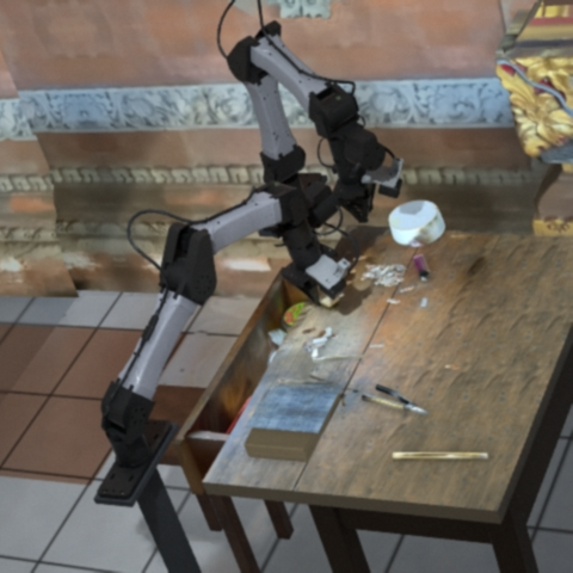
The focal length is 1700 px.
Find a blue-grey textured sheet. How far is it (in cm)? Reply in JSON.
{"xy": [281, 411], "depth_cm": 306.8}
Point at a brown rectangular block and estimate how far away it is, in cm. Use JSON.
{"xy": [297, 449], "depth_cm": 298.2}
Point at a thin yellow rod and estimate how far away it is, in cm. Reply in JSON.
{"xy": [464, 454], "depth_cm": 287.7}
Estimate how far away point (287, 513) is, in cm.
396.9
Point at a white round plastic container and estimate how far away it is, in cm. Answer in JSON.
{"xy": [429, 225], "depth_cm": 338.8}
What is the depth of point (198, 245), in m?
3.030
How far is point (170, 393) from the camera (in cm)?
383.8
